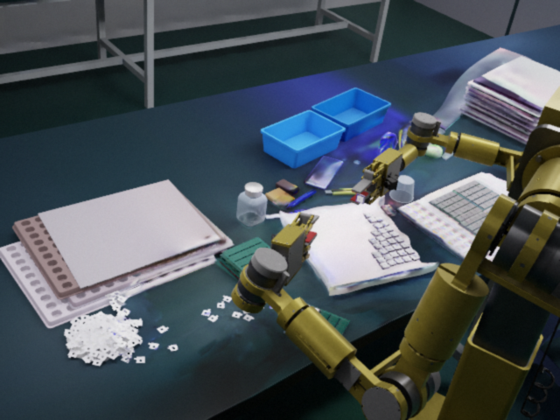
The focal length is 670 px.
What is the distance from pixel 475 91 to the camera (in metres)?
2.48

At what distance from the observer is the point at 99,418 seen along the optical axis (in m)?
1.29

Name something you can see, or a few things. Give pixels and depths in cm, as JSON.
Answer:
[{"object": "flat cover", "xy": [91, 251], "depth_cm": 162.0}, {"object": "blue bin", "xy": [302, 138], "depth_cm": 227.6}, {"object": "tray", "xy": [31, 232], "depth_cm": 165.8}]

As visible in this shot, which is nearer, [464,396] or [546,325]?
[464,396]

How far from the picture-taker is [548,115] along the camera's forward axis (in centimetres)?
110.8

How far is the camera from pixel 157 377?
1390 millimetres

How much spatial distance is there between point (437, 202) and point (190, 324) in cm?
88.2

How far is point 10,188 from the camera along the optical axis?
186.9 centimetres

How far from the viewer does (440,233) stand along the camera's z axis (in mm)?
1908

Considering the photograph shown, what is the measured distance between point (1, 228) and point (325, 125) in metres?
1.07

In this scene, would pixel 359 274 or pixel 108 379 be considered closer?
pixel 108 379

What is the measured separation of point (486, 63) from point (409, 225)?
140.8 cm

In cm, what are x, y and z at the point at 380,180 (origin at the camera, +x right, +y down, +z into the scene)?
(24.6, -7.2, 165.8)

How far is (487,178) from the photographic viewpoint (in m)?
2.19

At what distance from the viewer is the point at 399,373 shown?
3.579ft

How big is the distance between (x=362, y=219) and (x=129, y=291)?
2.211 feet

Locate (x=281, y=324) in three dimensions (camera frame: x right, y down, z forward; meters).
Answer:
(0.002, 0.191, 1.130)

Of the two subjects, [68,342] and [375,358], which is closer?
[68,342]
